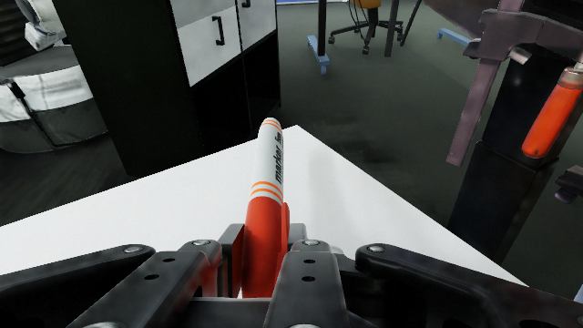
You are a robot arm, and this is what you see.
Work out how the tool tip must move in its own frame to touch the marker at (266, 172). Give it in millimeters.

left: 2, up: 32, forward: 24

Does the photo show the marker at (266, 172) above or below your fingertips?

above

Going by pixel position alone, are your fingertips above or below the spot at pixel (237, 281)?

above

